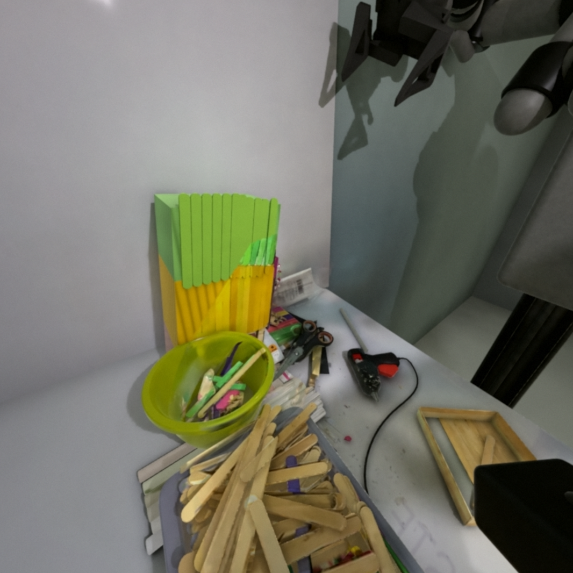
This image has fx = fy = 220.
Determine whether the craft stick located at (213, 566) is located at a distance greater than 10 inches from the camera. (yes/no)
No.
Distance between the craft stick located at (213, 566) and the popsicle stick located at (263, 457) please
2.4 inches.
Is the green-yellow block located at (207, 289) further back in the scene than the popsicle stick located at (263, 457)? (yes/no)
Yes.
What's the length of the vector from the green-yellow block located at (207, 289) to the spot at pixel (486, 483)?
10.5 inches.
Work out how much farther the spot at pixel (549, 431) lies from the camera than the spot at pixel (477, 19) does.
21.0 inches.
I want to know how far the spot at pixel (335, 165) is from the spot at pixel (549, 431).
62.3 inches.
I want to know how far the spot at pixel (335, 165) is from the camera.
18.5 inches.
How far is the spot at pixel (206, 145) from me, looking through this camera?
12.8 inches.
